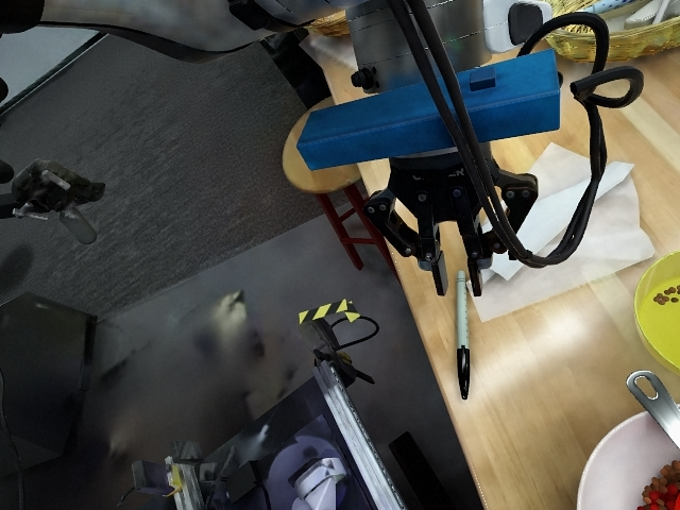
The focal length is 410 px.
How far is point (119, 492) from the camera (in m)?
1.646
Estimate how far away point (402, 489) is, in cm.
123.9
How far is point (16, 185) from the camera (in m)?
0.462
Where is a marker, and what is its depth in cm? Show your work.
Position in the image: (462, 317)
Edge pixels: (462, 271), (462, 345)
Size in the image = 345 - 271 = 74 px
Physical size ≈ 8.5 cm
Depth = focal length × physical size / size in the image = 410 × 8.5 / 74 = 47.1 cm
